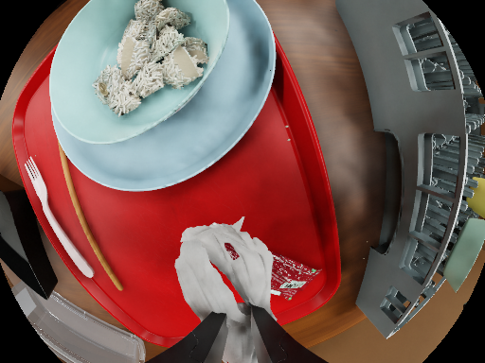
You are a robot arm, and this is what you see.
Where does the brown wooden chopstick sit laterally compared with the fingertips? Measure in millimetres. Say it as you would aloud.
=> Left one hundred sixty-six millimetres
depth of the brown wooden chopstick
Measure in millimetres. Say it as you would aloud.
=> One hundred two millimetres
